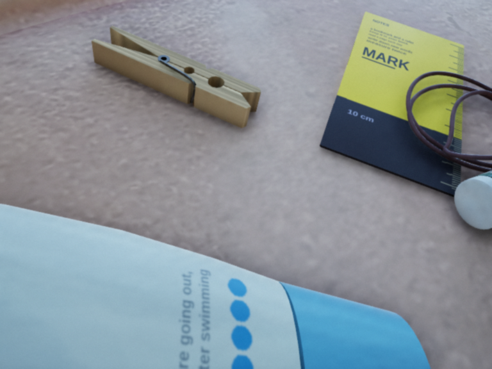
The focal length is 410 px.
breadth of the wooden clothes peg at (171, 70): 1.5 cm
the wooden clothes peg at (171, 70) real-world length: 6.1 cm
